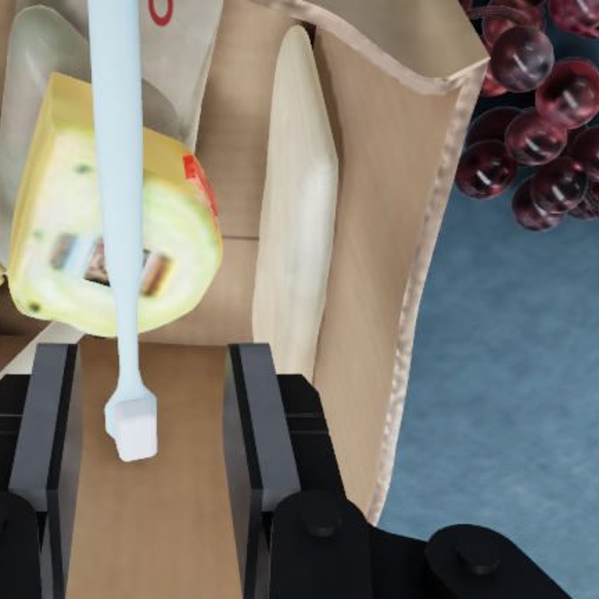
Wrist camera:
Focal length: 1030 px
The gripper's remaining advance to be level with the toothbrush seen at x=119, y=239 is 0.143 m.
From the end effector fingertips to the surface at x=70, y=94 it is 0.166 m.
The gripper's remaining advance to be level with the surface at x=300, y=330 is 0.132 m.
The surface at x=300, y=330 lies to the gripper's right.
